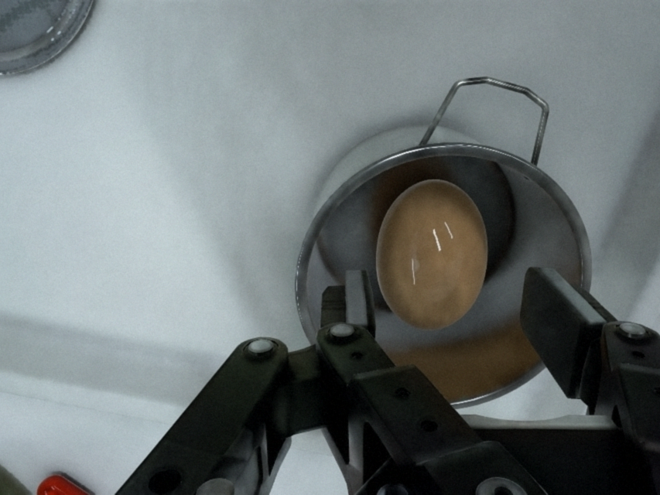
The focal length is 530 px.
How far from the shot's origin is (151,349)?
260 millimetres

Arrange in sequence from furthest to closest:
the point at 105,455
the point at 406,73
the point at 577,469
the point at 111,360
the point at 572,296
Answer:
1. the point at 105,455
2. the point at 111,360
3. the point at 406,73
4. the point at 572,296
5. the point at 577,469

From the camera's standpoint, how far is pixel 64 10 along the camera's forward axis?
0.668 ft

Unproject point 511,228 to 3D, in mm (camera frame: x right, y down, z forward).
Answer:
(80, -8, 234)

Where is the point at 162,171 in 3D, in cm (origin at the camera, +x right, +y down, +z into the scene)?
(-7.3, -3.3, 22.8)

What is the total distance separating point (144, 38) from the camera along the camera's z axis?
20.9 centimetres

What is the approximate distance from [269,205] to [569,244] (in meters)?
0.123

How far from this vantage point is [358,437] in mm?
97

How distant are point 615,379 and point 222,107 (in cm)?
17.6

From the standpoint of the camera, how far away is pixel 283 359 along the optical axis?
0.109m

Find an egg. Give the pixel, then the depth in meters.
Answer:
(411, 247), 0.195 meters

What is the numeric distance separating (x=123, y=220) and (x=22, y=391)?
9.3 cm

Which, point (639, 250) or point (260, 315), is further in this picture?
point (260, 315)

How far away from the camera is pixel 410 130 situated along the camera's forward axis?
0.204 meters

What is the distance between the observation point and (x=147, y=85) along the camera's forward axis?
8.47 inches

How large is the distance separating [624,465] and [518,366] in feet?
0.353

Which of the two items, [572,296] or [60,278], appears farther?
[60,278]

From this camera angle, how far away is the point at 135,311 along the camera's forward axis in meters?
0.253
